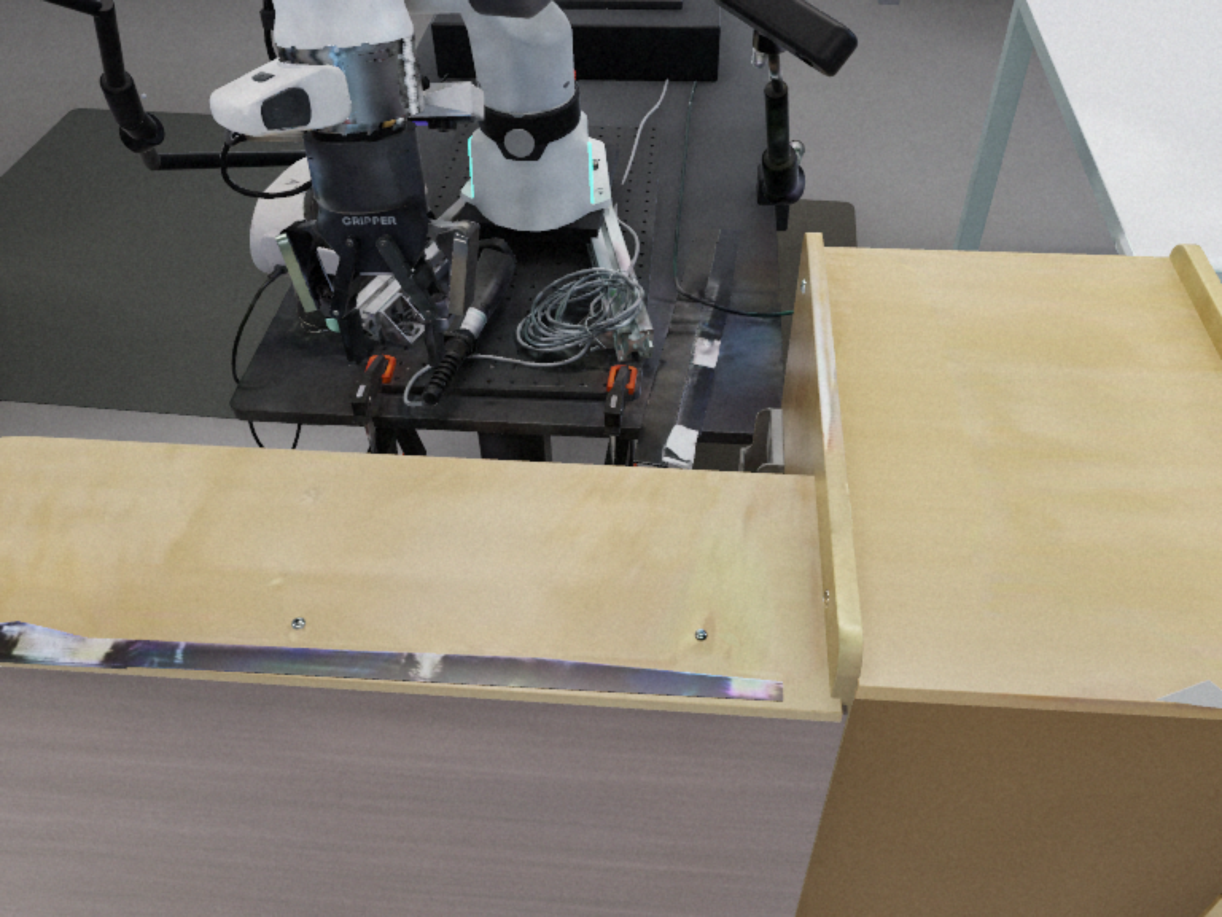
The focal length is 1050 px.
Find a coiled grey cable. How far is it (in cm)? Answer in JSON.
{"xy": [630, 312], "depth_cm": 112.1}
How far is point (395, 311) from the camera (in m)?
1.18
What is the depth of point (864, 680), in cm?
52.1
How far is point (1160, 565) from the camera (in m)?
0.57
